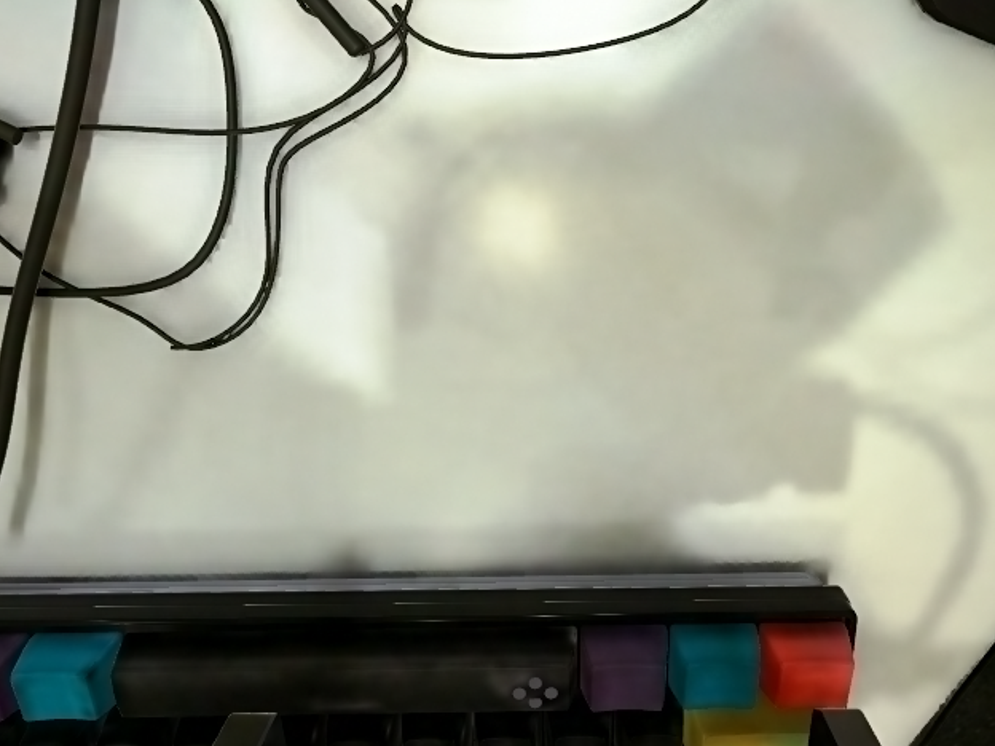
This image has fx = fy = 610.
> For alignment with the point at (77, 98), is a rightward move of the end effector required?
no
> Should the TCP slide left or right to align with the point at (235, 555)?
left
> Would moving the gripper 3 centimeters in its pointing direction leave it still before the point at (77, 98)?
yes
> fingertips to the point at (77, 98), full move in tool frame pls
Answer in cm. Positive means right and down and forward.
(-10.3, -10.7, 4.8)
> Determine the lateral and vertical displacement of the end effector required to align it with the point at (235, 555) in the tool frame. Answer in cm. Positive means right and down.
(-9.0, 1.6)
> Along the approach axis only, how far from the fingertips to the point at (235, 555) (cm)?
5.7
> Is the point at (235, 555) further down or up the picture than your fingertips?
up
